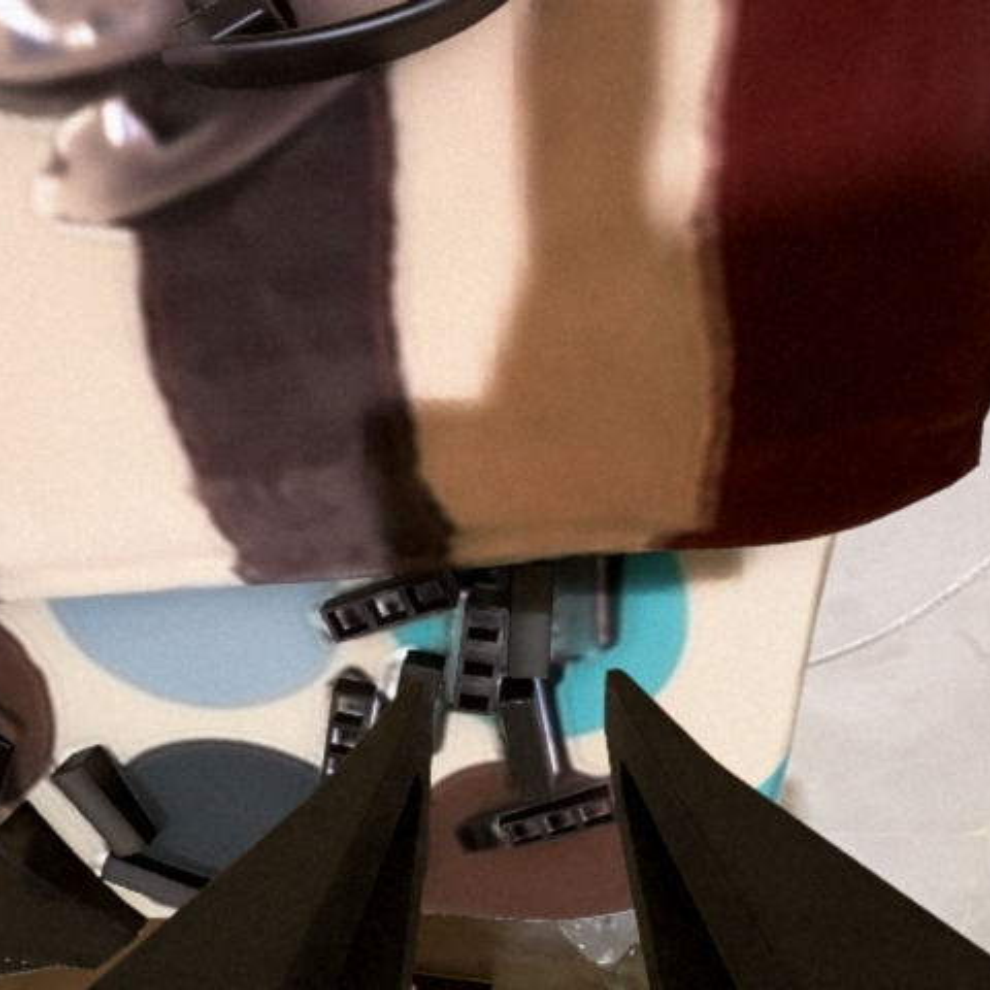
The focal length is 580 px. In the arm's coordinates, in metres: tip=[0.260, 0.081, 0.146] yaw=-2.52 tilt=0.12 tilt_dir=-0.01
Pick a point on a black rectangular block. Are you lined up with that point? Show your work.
Black rectangular block: pixel (526, 578)
Where the gripper would land: (531, 553)
Error right in the picture: about -0.003 m
Error up in the picture: about -0.015 m
Picture right, in the arm's axes = (cos(yaw), sin(yaw)) = (cos(-2.52), sin(-2.52)) = (-0.813, -0.582)
Picture up, in the arm's axes = (-sin(yaw), cos(yaw)) = (0.582, -0.813)
Move = error right * picture right + error up * picture up = -0.003 * (-0.813, -0.582) + (-0.015) * (0.582, -0.813) = (-0.006, 0.014) m
New position = tip + move = (0.260, 0.081) + (-0.006, 0.014) = (0.254, 0.095) m
Length of the move = sqrt((-0.006)^2 + 0.014^2) = 0.015 m
Lined up (within 0.02 m)? 0.015 < 0.02, so yes
